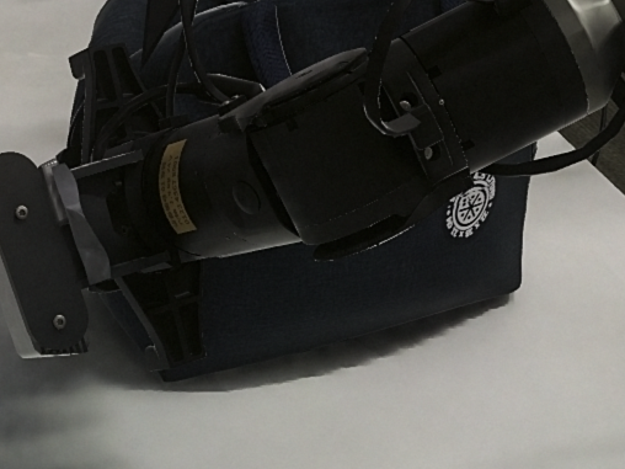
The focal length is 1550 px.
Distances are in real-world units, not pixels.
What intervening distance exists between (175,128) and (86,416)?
0.17m

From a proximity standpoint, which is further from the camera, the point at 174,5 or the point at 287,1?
the point at 287,1

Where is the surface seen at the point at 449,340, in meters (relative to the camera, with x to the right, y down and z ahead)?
(0.073, 0.057, 0.829)

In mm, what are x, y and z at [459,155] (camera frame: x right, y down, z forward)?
(52, -28, 547)

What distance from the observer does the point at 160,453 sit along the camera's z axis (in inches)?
28.49

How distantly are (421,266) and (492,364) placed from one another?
72 mm

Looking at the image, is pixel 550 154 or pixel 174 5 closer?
pixel 174 5

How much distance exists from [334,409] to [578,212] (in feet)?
0.86

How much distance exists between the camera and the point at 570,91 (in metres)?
0.55

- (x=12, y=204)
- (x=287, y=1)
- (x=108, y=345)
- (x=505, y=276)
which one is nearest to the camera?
(x=12, y=204)

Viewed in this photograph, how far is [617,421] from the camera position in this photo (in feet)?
2.60

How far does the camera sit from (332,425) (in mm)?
758

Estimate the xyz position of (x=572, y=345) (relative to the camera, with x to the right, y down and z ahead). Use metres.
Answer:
(0.141, 0.060, 0.841)

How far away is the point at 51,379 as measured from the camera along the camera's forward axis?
75.6cm

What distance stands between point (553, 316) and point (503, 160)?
0.11 metres

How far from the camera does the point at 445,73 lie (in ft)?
1.77

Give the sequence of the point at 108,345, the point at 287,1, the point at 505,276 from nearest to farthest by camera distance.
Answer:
1. the point at 287,1
2. the point at 108,345
3. the point at 505,276

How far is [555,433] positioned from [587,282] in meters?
0.14

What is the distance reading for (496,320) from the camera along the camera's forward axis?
850mm

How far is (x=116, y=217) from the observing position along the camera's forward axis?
0.63 metres

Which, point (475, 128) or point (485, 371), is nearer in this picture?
point (475, 128)

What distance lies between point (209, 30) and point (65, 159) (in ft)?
0.31

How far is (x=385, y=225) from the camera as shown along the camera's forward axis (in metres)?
0.57
